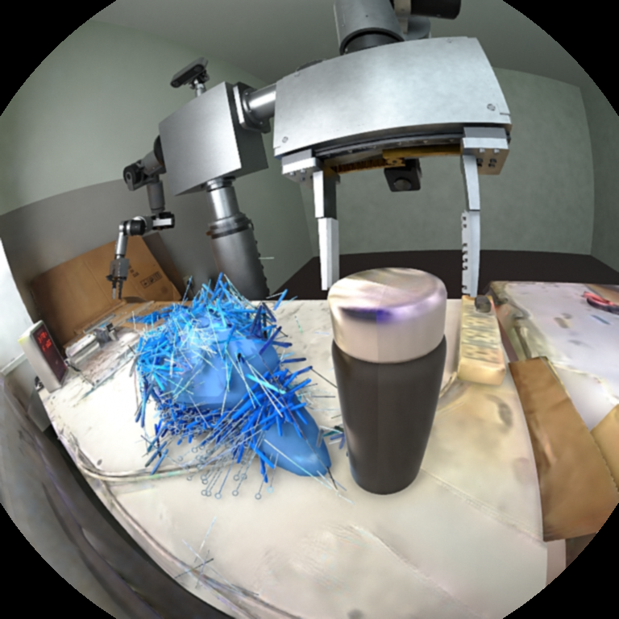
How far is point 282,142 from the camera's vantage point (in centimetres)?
13.8

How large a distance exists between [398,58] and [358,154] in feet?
0.242

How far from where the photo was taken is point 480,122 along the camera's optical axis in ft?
0.260

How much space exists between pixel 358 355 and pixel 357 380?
0.61 inches

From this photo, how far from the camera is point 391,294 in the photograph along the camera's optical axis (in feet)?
0.404

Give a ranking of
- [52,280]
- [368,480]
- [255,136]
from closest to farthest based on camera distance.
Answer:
[368,480] < [255,136] < [52,280]

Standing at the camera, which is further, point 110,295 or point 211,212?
point 110,295

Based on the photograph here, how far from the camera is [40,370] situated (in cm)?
38.1

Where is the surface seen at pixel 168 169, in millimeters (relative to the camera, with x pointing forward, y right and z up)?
(685, -489, 486)

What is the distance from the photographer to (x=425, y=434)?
15.0cm

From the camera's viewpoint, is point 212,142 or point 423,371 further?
point 212,142

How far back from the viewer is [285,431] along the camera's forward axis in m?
0.253

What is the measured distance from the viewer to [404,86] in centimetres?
9.4

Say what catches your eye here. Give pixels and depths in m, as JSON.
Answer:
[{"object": "flat brown cardboard", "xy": [550, 417], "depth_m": 0.170}, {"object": "dark cylindrical container", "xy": [392, 412], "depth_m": 0.130}]

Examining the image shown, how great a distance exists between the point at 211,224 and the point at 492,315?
810 mm

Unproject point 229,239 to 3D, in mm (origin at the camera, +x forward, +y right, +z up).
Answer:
(757, -257, 223)

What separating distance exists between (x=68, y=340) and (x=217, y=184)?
93.6 centimetres

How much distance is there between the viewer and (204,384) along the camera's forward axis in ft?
0.880
